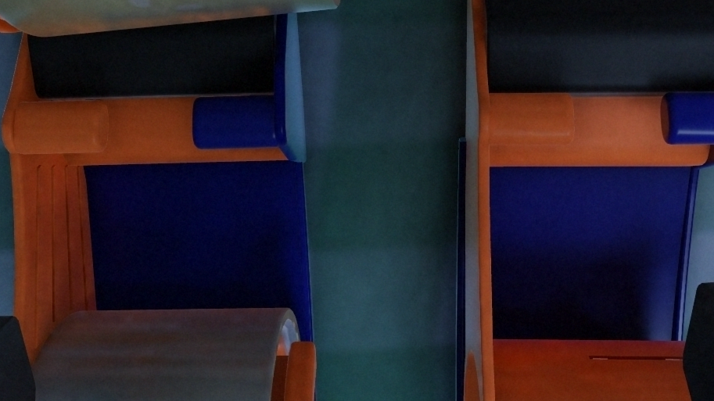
I need to point straight at the surface at (48,352). How much left/right, how much up/down in centimetres? 6.3cm to the left and 5.2cm down.
How far must I translate sideways so my jaws align with the surface at (379,376) in centimetres? 0.8cm to the right.
Distance the end effector must still advance to draw level with the surface at (48,352) in centimetres? Approx. 5.1cm.
Find: distance between gripper tips and the surface at (3,43). (in centimetres) Approx. 13.9cm.
How far in the gripper's pointing direction does the surface at (379,376) lie beyond the fingertips in centimetres? Approx. 9.1cm.
Given the wrist camera frame, should the end effector be moved up or down to point directly at the surface at (379,376)? Down.
